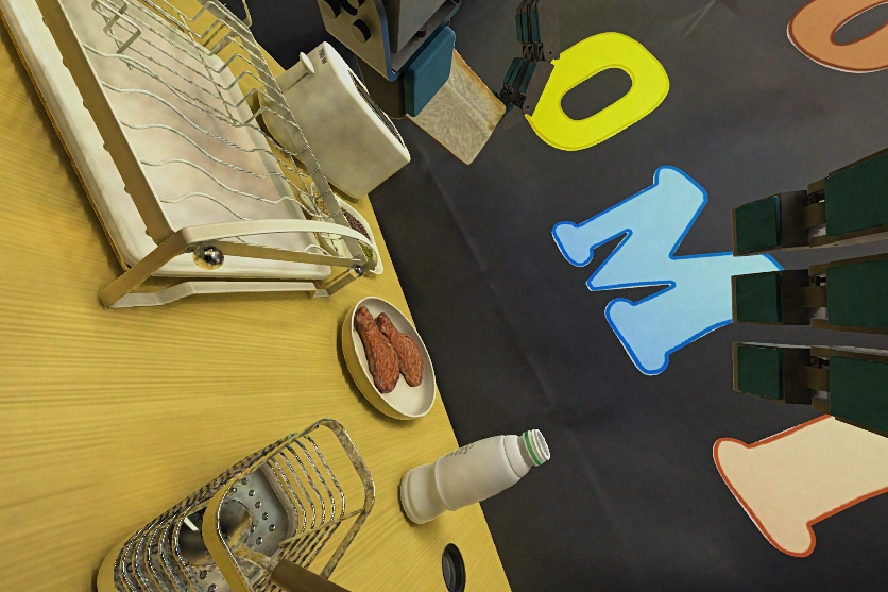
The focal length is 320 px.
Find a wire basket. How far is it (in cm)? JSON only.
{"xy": [157, 579], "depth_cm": 15.9}
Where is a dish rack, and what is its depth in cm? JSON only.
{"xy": [152, 213], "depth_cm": 22.0}
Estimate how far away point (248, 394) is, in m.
0.299
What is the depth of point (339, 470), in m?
0.349
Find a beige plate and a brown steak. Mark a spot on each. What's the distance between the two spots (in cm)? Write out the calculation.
Beige plate: at (405, 406), depth ~ 51.3 cm
Brown steak: at (379, 366), depth ~ 48.0 cm
Offset in the image plane ~ 7.8 cm
Depth offset = 51.3 - 48.0 = 3.3 cm
Straight-line distance = sqrt(offset in the image plane**2 + depth offset**2) = sqrt(7.8**2 + 3.3**2) = 8.5 cm
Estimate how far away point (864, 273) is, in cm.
10.7
